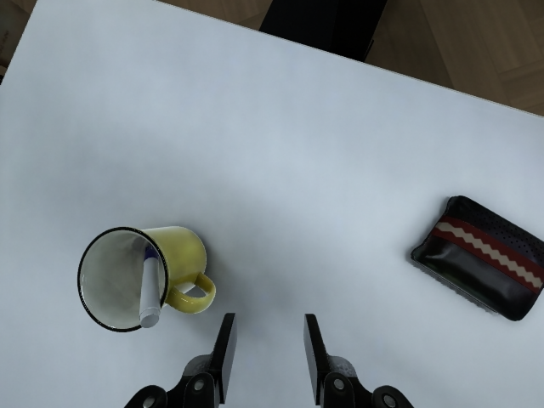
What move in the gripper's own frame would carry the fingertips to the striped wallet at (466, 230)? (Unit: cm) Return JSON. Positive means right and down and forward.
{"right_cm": 19.6, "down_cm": -3.8, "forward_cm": 7.3}
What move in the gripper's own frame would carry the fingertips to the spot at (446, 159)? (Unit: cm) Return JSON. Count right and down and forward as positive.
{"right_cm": 20.5, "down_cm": -10.9, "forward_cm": 12.1}
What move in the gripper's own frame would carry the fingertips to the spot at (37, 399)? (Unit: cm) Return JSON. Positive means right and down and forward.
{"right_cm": -34.6, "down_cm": 23.9, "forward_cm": 10.6}
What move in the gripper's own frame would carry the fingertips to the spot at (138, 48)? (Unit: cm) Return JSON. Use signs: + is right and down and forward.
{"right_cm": -20.4, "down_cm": -27.5, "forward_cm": 23.0}
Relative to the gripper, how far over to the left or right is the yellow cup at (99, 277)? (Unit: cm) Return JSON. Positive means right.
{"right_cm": -17.8}
